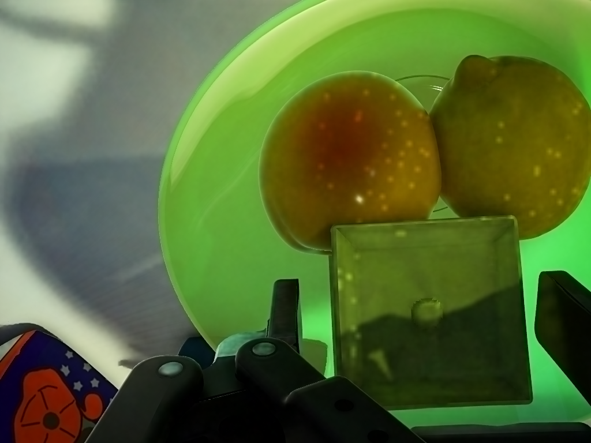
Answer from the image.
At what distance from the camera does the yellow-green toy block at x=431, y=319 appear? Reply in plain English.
From the lens, the yellow-green toy block at x=431, y=319 is about 15.8 cm away.
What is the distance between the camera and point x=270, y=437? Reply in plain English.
In this image, the depth of point x=270, y=437 is roughly 11.6 cm.
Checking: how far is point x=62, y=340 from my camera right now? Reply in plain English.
The camera is separated from point x=62, y=340 by 30.1 cm.
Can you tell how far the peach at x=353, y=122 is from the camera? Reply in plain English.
The camera depth at the peach at x=353, y=122 is 16.1 cm.
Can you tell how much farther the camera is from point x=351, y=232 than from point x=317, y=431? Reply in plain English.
The distance from the camera to point x=351, y=232 minus the distance to point x=317, y=431 comes out to 7.6 cm.
